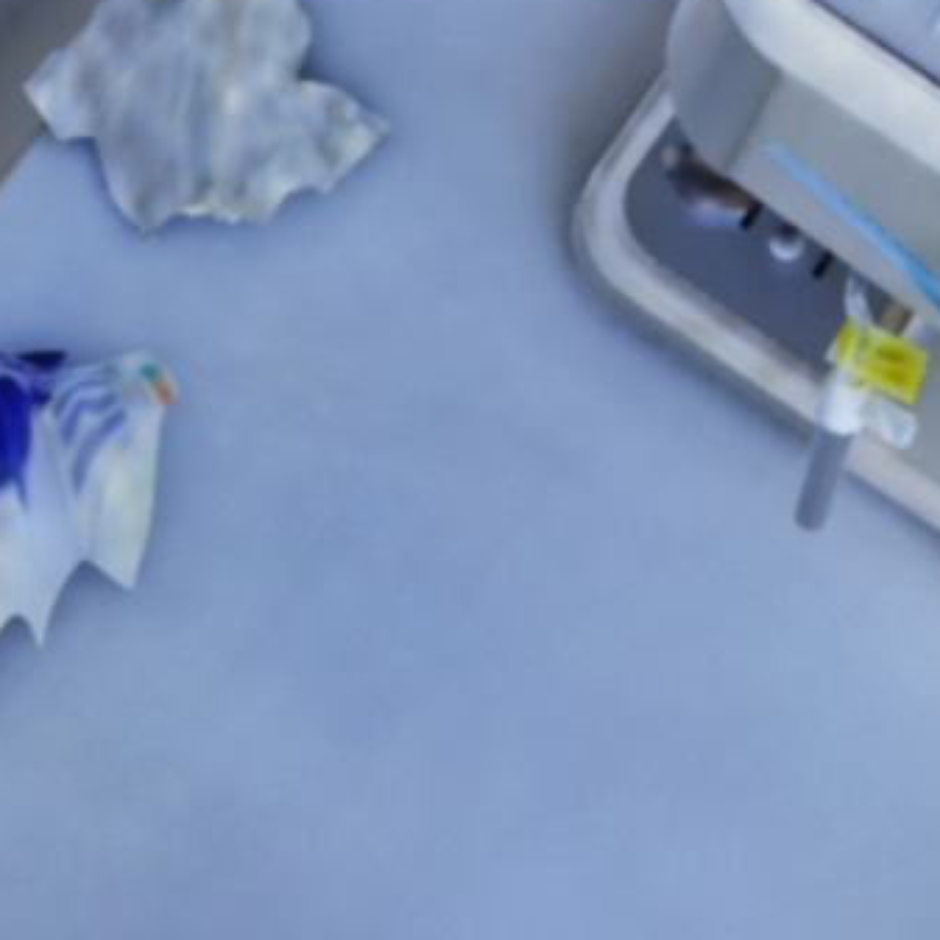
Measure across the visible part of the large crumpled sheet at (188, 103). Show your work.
True span ≈ 8.1 cm
Endpoints: (102, 161), (311, 23)
Apparent span = √((311 - 102)² + (161 - 23)²) = 250 px
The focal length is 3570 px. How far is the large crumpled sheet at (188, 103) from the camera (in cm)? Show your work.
Depth = focal length × true span / apparent span = 3570 × 8.1 / 250 = 115.7 cm
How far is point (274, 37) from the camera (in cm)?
114.7
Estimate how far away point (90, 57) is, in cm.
115.4
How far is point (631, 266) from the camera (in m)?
1.129
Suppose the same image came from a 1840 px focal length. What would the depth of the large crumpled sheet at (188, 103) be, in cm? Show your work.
Depth = focal length × true span / apparent span = 1840 × 8.1 / 250 = 59.6 cm
